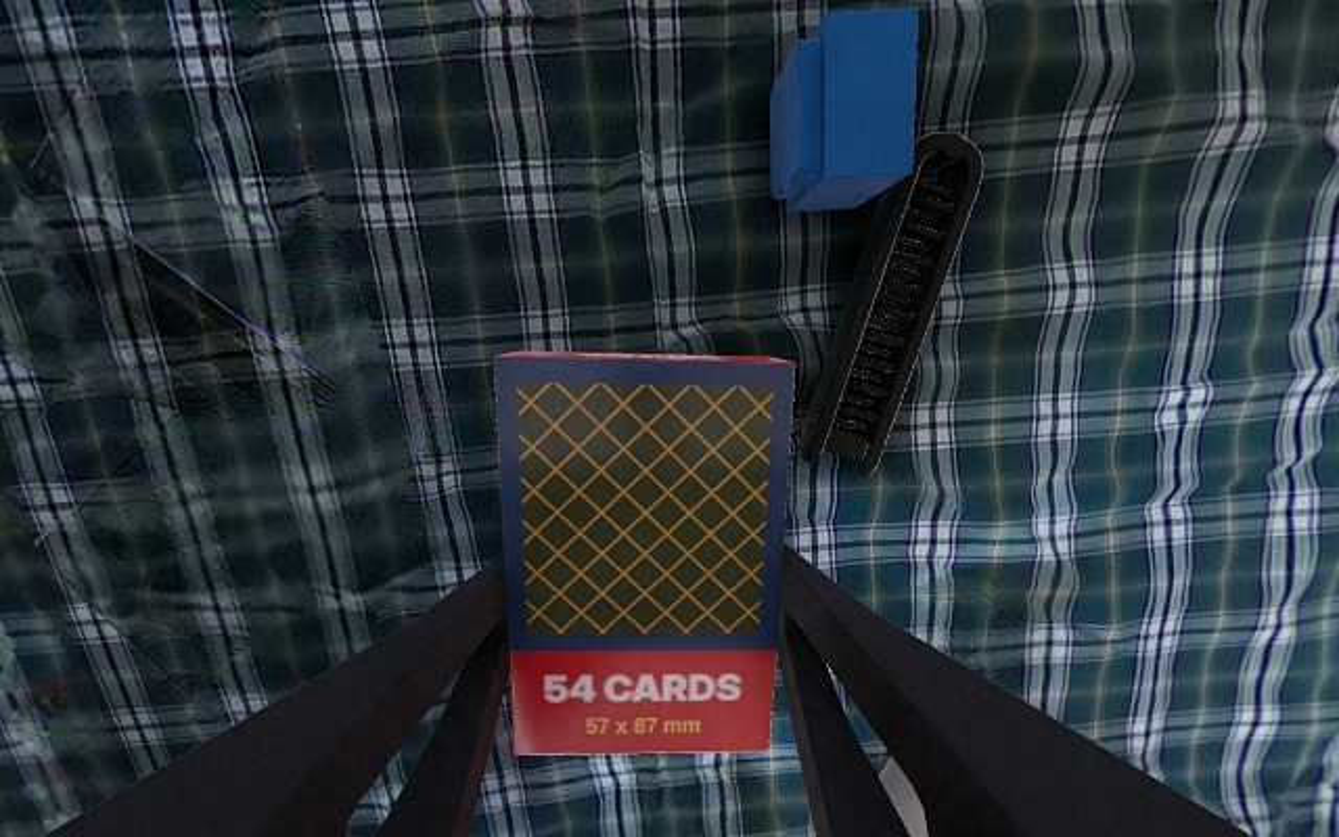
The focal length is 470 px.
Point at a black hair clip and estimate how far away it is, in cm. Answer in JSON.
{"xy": [890, 379], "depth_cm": 13.3}
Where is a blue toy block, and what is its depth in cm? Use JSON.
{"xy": [823, 118], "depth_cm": 10.0}
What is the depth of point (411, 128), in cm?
12.7
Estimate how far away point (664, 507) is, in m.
0.097
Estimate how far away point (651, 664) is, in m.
0.104
